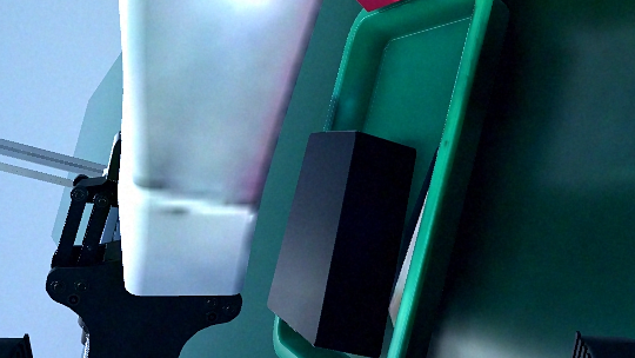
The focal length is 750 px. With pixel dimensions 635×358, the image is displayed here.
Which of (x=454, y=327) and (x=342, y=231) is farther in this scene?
(x=342, y=231)

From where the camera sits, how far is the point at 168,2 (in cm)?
23.8

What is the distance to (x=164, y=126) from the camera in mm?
242

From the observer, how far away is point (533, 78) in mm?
403

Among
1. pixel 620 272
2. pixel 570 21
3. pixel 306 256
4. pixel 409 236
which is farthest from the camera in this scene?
pixel 306 256

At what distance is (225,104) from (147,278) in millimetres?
70

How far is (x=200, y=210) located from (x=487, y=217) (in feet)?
0.670

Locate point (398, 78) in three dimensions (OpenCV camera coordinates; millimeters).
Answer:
(60, -75, 558)

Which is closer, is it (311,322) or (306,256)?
(311,322)

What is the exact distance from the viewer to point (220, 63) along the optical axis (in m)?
0.245

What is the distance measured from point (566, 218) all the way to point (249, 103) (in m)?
0.177

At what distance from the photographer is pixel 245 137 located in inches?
9.93

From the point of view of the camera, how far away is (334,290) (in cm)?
46.8

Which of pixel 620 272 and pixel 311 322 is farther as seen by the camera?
pixel 311 322

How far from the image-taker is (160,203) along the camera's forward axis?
250 mm

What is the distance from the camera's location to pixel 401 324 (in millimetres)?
406

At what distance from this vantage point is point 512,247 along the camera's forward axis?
1.258ft

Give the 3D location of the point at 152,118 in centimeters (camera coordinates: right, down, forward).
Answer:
(-5.3, -2.0, 24.1)

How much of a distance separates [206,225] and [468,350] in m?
0.195

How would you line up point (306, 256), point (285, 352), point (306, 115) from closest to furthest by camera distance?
1. point (306, 256)
2. point (285, 352)
3. point (306, 115)

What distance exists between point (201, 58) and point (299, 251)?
0.298 metres

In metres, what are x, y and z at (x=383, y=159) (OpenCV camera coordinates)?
(0.044, -0.013, 0.490)
